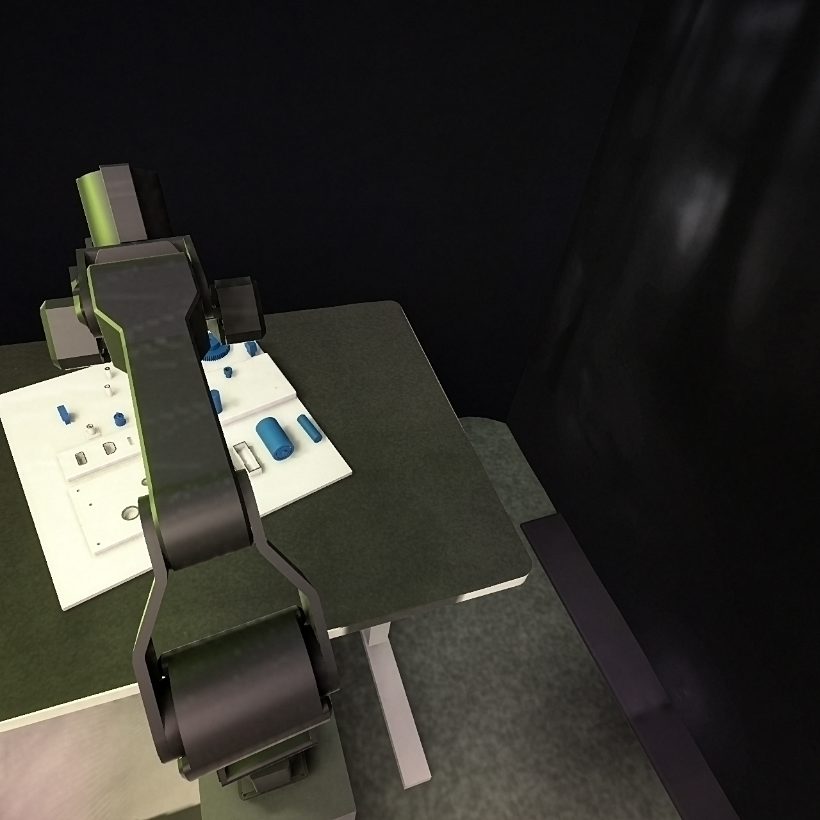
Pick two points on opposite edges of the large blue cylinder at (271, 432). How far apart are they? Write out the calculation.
Physical size ≈ 6.6 cm
Endpoints: (262, 419), (287, 457)
Size in the image = √((287 − 262)² + (457 − 419)²) = 45 px
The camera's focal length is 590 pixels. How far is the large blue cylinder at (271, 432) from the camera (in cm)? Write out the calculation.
Distance = focal length × physical size / size in the image = 590 × 6.6 / 45 = 86.5 cm
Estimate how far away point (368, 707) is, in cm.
143.0
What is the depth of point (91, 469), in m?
0.780
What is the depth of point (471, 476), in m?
0.857
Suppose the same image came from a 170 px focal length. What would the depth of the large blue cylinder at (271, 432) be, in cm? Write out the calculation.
Distance = focal length × physical size / size in the image = 170 × 6.6 / 45 = 24.9 cm
